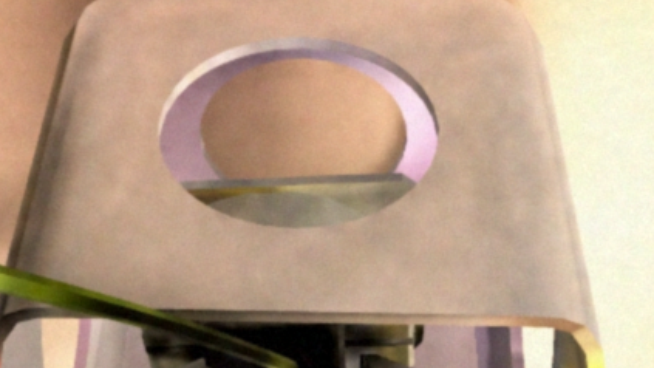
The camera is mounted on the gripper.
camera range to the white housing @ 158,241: 5.8 in
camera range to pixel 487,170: 6.2 in
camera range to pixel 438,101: 6.6 in
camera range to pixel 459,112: 6.5 in
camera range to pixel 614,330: 10.6 in
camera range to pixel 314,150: 8.9 in
